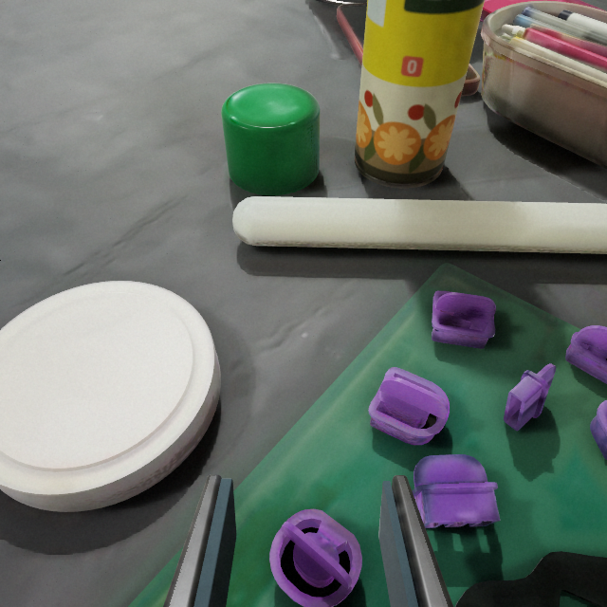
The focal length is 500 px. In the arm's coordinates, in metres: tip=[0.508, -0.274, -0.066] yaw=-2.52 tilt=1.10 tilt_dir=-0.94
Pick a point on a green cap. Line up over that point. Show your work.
Green cap: pixel (267, 135)
Spot straight below the gripper: (306, 538)
Offset right in the picture ≈ -0.022 m
Offset up in the picture ≈ 0.200 m
Picture right, in the arm's axes = (cos(yaw), sin(yaw)) = (cos(-2.52), sin(-2.52)) = (-0.813, -0.582)
Picture up, in the arm's axes = (-sin(yaw), cos(yaw)) = (0.582, -0.813)
Move = offset right × picture right + offset up × picture up = -0.022 × (-0.813, -0.582) + 0.200 × (0.582, -0.813) = (0.134, -0.150) m
Target = tip + move = (0.508, -0.274) + (0.134, -0.150) = (0.642, -0.424) m
Distance to move = √(0.134² + (-0.150)²) = 0.201 m
Lined up before the move (within 0.02 m)? 0.201 ≥ 0.02, so no
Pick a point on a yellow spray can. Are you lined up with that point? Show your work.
Yellow spray can: pixel (393, 91)
Spot straight below the gripper: (306, 538)
Offset right in the picture ≈ 0.045 m
Offset up in the picture ≈ 0.209 m
Picture right, in the arm's axes = (cos(yaw), sin(yaw)) = (cos(-2.52), sin(-2.52)) = (-0.813, -0.582)
Picture up, in the arm's axes = (-sin(yaw), cos(yaw)) = (0.582, -0.813)
Move = offset right × picture right + offset up × picture up = 0.045 × (-0.813, -0.582) + 0.209 × (0.582, -0.813) = (0.085, -0.196) m
Target = tip + move = (0.508, -0.274) + (0.085, -0.196) = (0.593, -0.470) m
Distance to move = √(0.085² + (-0.196)²) = 0.214 m
Lined up (within 0.02 m)? 0.214 ≥ 0.02, so no
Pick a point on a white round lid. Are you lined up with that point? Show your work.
White round lid: pixel (90, 392)
Spot straight below the gripper: (306, 538)
Offset right in the picture ≈ -0.085 m
Offset up in the picture ≈ 0.052 m
Picture right, in the arm's axes = (cos(yaw), sin(yaw)) = (cos(-2.52), sin(-2.52)) = (-0.813, -0.582)
Picture up, in the arm's axes = (-sin(yaw), cos(yaw)) = (0.582, -0.813)
Move = offset right × picture right + offset up × picture up = -0.085 × (-0.813, -0.582) + 0.052 × (0.582, -0.813) = (0.099, 0.007) m
Target = tip + move = (0.508, -0.274) + (0.099, 0.007) = (0.607, -0.267) m
Distance to move = √(0.099² + 0.007²) = 0.099 m
Lined up (within 0.02 m)? 0.099 ≥ 0.02, so no
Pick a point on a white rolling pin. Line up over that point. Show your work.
White rolling pin: pixel (297, 214)
Spot straight below the gripper: (306, 538)
Offset right in the picture ≈ -0.005 m
Offset up in the picture ≈ 0.151 m
Picture right, in the arm's axes = (cos(yaw), sin(yaw)) = (cos(-2.52), sin(-2.52)) = (-0.813, -0.582)
Picture up, in the arm's axes = (-sin(yaw), cos(yaw)) = (0.582, -0.813)
Move = offset right × picture right + offset up × picture up = -0.005 × (-0.813, -0.582) + 0.151 × (0.582, -0.813) = (0.092, -0.120) m
Target = tip + move = (0.508, -0.274) + (0.092, -0.120) = (0.600, -0.394) m
Distance to move = √(0.092² + (-0.120)²) = 0.151 m
Lined up before the move (within 0.02 m)? 0.151 ≥ 0.02, so no
